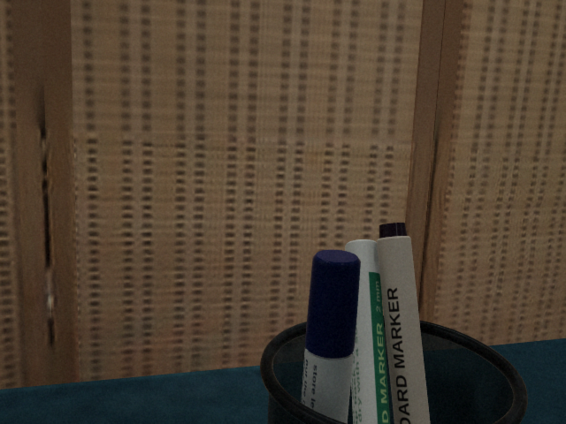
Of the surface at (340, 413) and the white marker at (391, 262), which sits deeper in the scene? It's the white marker at (391, 262).
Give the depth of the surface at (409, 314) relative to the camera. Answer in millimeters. Its depth is about 227 millimetres.
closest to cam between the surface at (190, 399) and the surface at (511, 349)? It looks like the surface at (190, 399) is nearer.
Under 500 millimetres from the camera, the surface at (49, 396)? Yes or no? Yes.
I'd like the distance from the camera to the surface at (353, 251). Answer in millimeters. About 239 millimetres from the camera.
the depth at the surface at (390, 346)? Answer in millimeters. The surface at (390, 346) sits about 229 millimetres away.
